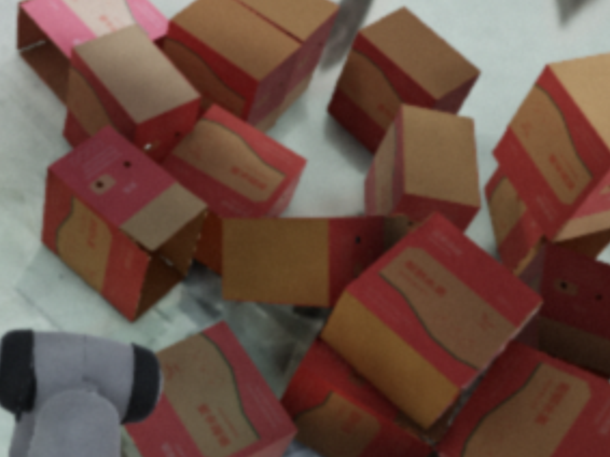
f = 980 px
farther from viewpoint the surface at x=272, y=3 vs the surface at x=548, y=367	the surface at x=272, y=3
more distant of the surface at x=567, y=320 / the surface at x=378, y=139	the surface at x=378, y=139
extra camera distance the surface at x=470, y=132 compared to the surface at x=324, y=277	0.40 m
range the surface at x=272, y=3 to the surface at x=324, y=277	0.79 m
